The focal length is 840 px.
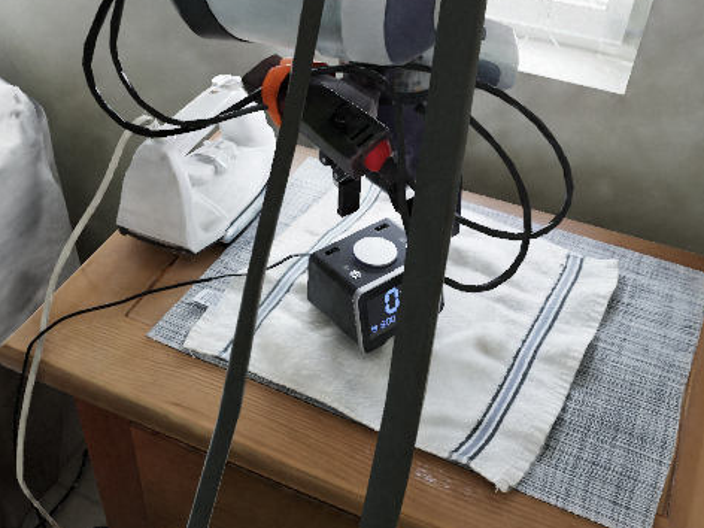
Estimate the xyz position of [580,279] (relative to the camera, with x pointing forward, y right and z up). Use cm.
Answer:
(83.9, 22.0, -1.6)

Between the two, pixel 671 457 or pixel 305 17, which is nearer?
pixel 305 17

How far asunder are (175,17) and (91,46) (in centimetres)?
60.2

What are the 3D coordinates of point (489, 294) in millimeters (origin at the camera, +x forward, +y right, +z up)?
(821, 131, -30)

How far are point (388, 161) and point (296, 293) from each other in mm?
274

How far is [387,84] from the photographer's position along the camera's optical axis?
577mm

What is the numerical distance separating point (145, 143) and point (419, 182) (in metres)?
0.710

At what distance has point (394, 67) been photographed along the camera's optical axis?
1.944 feet

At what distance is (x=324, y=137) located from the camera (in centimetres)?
57.4

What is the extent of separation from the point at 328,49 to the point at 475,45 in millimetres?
432

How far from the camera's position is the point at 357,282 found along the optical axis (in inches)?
28.54

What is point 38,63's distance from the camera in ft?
4.025

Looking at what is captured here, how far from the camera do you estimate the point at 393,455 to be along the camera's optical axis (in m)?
0.104

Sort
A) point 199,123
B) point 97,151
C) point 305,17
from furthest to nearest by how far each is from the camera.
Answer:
point 97,151, point 199,123, point 305,17

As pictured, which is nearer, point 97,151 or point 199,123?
point 199,123

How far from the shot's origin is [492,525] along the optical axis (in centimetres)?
63.4

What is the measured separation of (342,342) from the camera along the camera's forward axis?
75.9 cm
